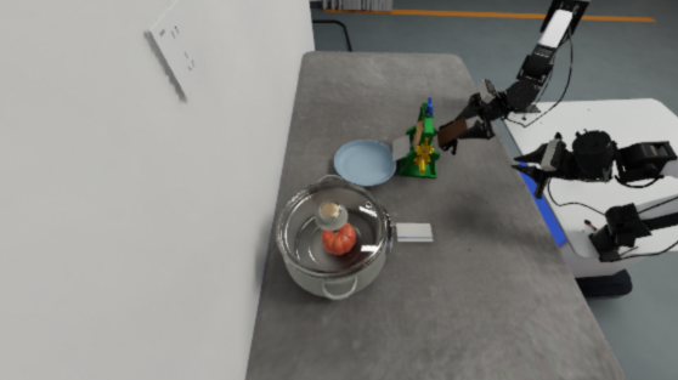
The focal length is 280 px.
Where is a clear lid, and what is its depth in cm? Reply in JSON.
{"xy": [337, 213], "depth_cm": 57.1}
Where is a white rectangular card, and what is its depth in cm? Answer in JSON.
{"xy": [418, 232], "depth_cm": 76.8}
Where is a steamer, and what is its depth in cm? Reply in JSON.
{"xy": [333, 288], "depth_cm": 58.3}
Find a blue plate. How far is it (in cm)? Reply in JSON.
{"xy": [352, 165], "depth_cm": 90.5}
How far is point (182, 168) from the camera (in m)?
0.368
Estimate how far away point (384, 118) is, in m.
1.070
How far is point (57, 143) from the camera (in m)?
0.211
